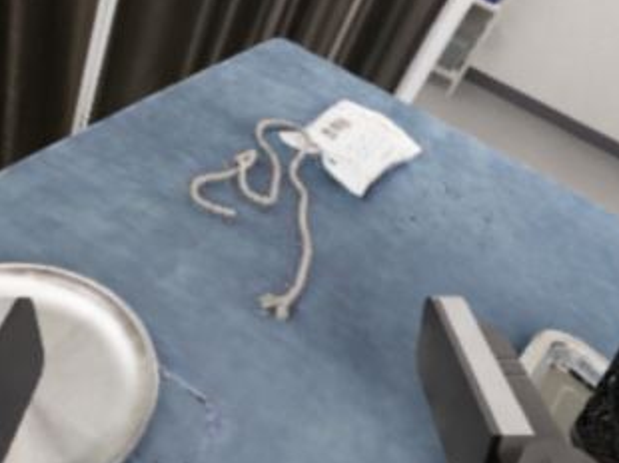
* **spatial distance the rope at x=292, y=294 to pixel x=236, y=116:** 24 cm.
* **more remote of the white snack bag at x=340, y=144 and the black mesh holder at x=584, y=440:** The white snack bag.
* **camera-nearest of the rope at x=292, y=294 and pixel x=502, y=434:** Pixel x=502, y=434.
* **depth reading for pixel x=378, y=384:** 38 cm.
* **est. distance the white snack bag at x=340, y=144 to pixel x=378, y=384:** 27 cm.
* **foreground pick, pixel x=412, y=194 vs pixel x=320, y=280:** Pixel x=320, y=280.
